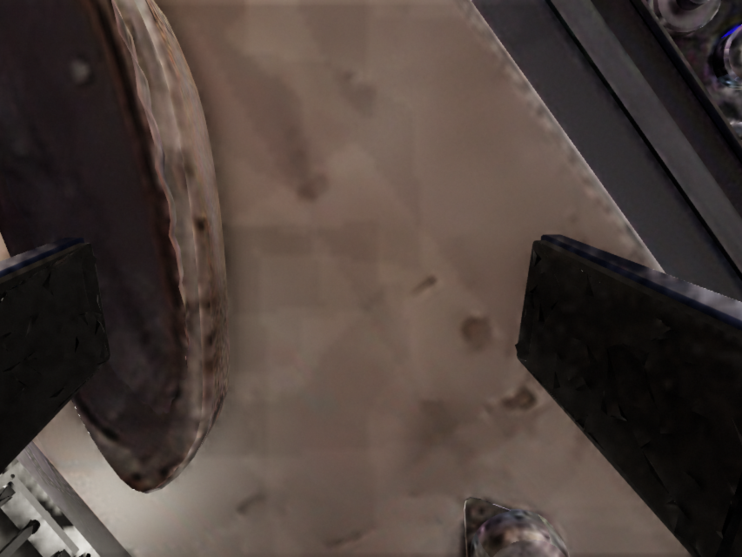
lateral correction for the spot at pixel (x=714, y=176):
right: 14.2cm
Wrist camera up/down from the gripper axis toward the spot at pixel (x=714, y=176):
up
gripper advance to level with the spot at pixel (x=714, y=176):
7.9cm
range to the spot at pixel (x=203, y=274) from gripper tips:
4.4cm
